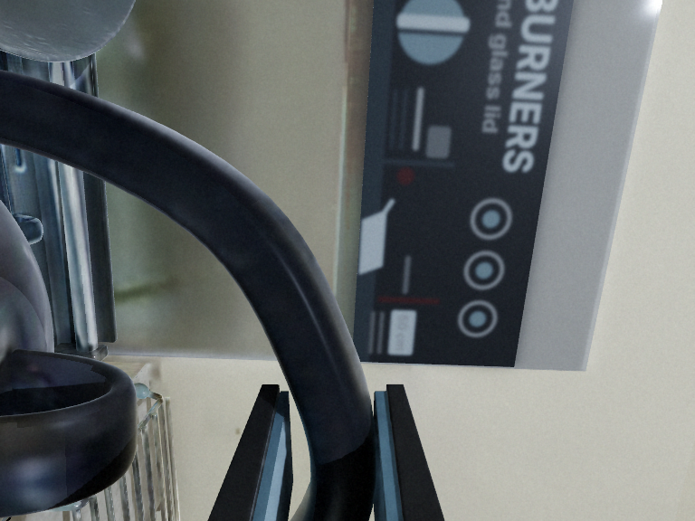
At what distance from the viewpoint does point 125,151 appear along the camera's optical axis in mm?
92

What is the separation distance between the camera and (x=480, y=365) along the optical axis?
44.0cm

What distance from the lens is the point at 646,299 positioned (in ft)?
1.413

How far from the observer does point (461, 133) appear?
38.4 centimetres

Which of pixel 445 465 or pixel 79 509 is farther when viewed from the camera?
pixel 445 465

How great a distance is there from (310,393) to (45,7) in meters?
0.291

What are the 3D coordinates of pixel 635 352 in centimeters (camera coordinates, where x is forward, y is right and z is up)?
(44.5, 26.7, -8.5)

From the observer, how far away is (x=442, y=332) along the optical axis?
16.92 inches

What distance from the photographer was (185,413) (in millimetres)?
483

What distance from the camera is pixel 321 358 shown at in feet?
0.319

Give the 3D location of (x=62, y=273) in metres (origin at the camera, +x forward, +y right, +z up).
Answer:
(0.397, -0.235, -0.011)

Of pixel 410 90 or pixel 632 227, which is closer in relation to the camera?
pixel 410 90

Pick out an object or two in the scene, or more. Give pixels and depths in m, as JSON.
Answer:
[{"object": "black cookware", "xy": [218, 186], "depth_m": 0.093}, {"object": "metal wire rack", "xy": [141, 393], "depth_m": 0.427}]

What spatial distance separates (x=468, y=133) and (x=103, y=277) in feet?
1.061

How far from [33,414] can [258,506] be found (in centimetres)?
5.7

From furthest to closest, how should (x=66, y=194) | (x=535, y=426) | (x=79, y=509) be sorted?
(x=535, y=426), (x=66, y=194), (x=79, y=509)

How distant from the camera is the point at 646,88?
1.258ft

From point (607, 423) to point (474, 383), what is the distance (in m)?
0.137
